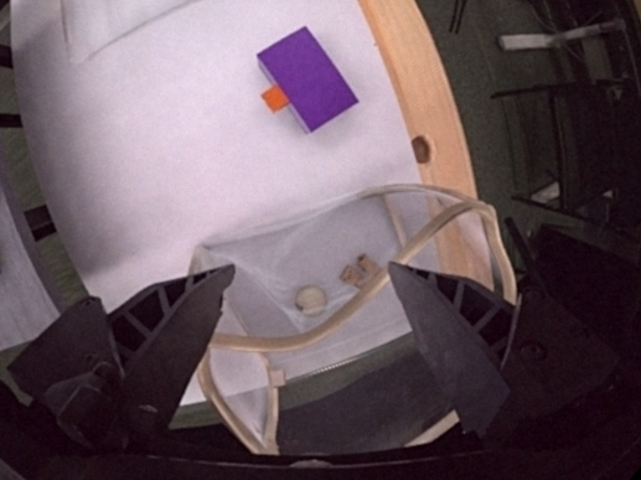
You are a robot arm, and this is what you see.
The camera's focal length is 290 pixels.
(1) what's the in-plane offset to the purple box @ column 316, row 75 from the tool tip's line
Report lengths in centimeters.
Solution: Right 0.5 cm, then up 11.3 cm.
(2) Is the purple box @ column 316, row 75 beyond where the jaws end up after a 10 cm advance along their pointing direction? Yes or no?
Solution: Yes.
(3) In the gripper's own frame, what is the left/right and up/down move toward the spot at pixel column 314, row 115 (centimeters)?
Solution: Right 0.2 cm, then up 7.1 cm.
(4) To line the hand up with the spot at pixel column 295, row 55, how far left or right, and how far up or down (centimeters)?
Solution: Left 1.6 cm, then up 13.3 cm.
